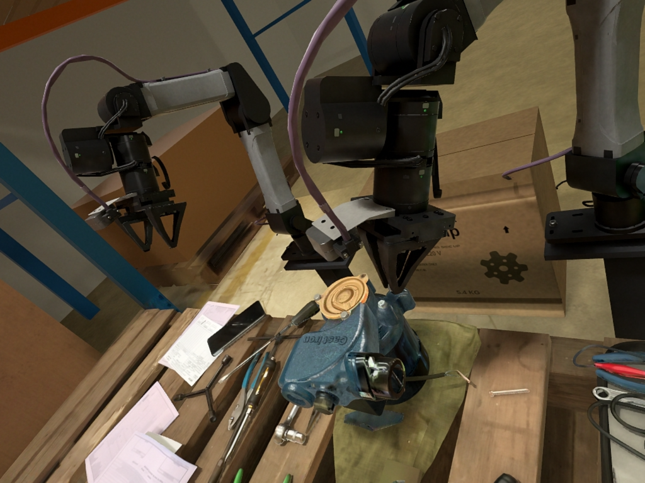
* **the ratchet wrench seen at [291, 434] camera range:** 598 mm
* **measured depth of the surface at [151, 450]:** 694 mm
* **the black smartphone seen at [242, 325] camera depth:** 919 mm
